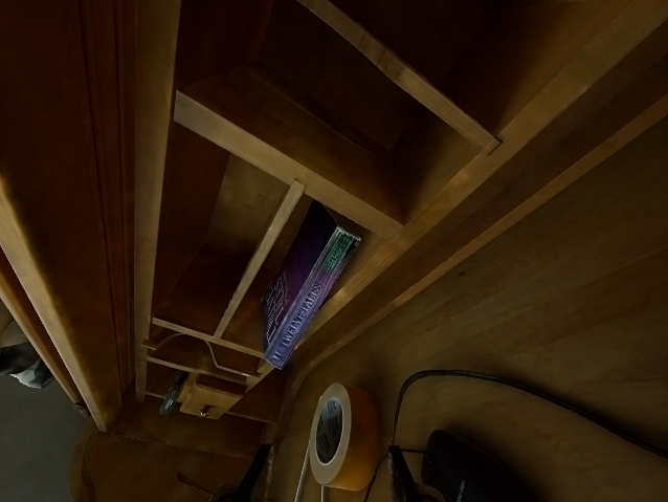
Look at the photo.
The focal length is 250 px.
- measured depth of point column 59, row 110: 11 cm
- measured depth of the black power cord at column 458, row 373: 25 cm
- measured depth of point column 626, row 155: 22 cm
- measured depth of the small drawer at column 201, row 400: 46 cm
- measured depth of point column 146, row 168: 17 cm
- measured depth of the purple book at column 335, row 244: 22 cm
